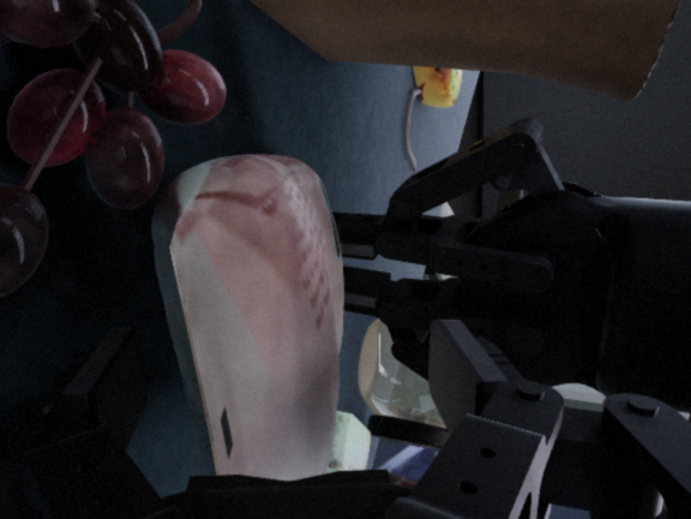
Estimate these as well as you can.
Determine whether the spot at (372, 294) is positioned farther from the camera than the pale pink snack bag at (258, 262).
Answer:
Yes.
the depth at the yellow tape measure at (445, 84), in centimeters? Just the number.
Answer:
49.8
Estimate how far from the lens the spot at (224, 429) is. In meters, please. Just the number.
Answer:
0.105
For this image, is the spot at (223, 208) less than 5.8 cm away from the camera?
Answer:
No.
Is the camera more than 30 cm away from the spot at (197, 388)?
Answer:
No.
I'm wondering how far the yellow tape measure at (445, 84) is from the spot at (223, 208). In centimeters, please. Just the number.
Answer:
42.2
